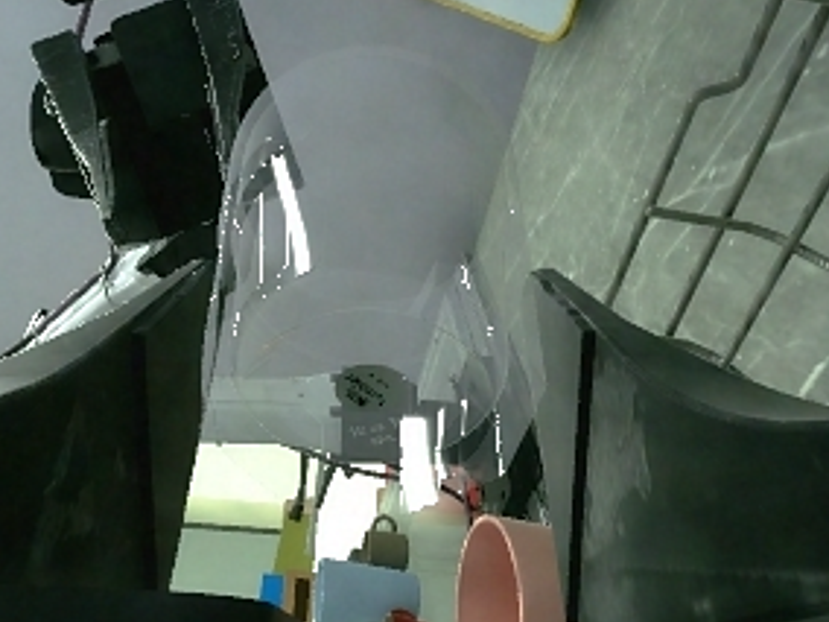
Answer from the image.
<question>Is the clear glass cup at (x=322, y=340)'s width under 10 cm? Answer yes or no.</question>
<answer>yes</answer>
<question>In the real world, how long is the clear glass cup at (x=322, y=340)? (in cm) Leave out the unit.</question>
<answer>11.1</answer>
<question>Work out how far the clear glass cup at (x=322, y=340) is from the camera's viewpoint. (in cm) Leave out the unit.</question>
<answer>12.1</answer>
